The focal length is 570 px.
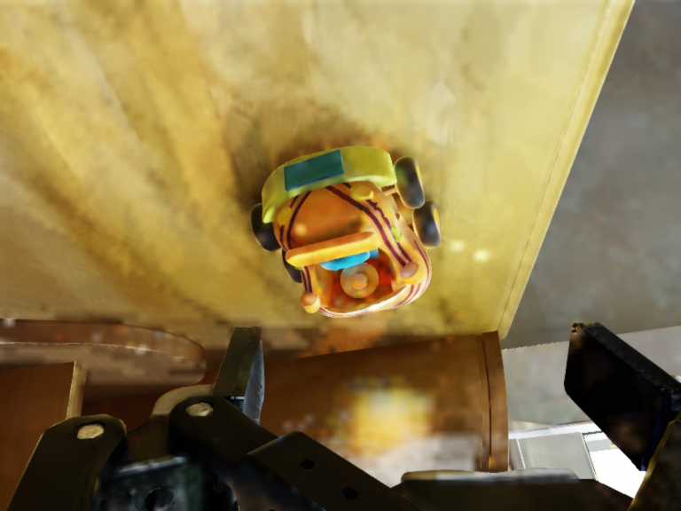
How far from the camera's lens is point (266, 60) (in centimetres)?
25.5

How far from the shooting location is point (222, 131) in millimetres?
289

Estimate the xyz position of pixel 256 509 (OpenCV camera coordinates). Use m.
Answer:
(-0.013, 0.039, 0.088)

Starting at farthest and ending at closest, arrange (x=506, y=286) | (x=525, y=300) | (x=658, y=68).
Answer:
(x=658, y=68), (x=525, y=300), (x=506, y=286)

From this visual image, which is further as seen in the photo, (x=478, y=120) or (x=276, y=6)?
(x=478, y=120)

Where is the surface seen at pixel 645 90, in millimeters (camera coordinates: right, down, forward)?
(440, -239, 829)

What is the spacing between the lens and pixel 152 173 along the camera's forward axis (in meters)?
0.309

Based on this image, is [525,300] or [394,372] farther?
[525,300]

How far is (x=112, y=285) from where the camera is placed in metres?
0.399

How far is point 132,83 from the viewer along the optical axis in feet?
0.847

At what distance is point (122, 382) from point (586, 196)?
0.592m

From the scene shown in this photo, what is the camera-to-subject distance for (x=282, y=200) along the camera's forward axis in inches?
11.59

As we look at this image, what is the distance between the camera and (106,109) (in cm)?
26.9

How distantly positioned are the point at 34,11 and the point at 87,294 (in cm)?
22.7

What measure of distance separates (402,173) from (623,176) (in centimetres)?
56.7

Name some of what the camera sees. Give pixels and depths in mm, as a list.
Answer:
- orange toy car (316, 217): 281 mm

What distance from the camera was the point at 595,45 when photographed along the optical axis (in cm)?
26.9

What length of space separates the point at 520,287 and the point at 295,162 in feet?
0.846
